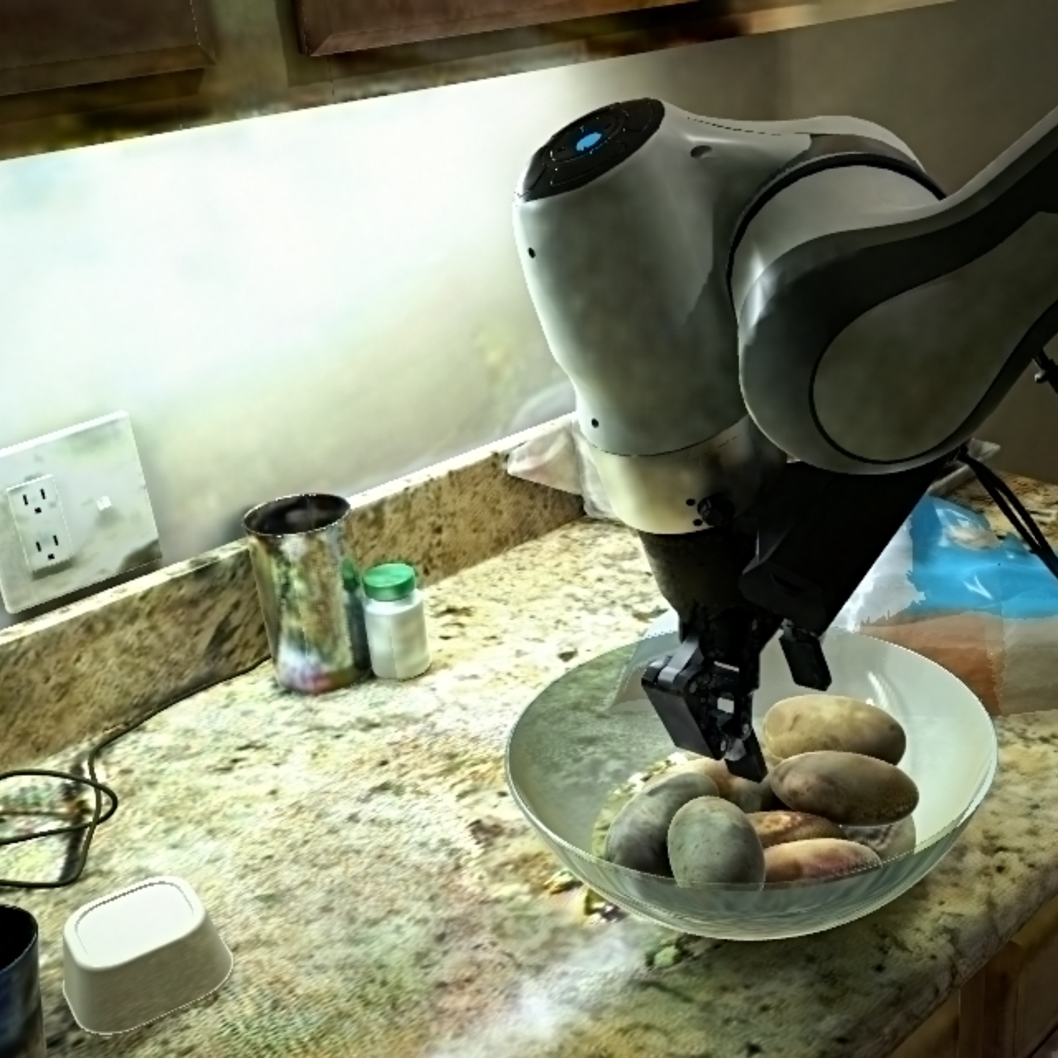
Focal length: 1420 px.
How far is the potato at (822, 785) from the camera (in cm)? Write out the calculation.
True span: about 9.2 cm
Edges: (770, 777), (919, 801)
Span in pixels = sqrt((919 - 770)^2 + (801 - 777)^2) = 151 px
Distance from the camera = focal length * true span / span in pixels = 1420 * 9.2 / 151 = 86.5 cm
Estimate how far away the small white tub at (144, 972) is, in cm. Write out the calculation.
True span: about 9.4 cm
Edges: (62, 989), (213, 921)
Span in pixels = sqrt((213 - 62)^2 + (989 - 921)^2) = 166 px
Distance from the camera = focal length * true span / span in pixels = 1420 * 9.4 / 166 = 80.4 cm
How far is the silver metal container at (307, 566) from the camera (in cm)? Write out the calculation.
True span: about 16.0 cm
Edges: (292, 496), (335, 690)
Span in pixels = sqrt((335 - 292)^2 + (690 - 496)^2) = 199 px
Distance from the camera = focal length * true span / span in pixels = 1420 * 16.0 / 199 = 114.2 cm
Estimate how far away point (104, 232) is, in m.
1.017
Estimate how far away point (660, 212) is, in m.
0.561
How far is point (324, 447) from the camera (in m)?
1.200
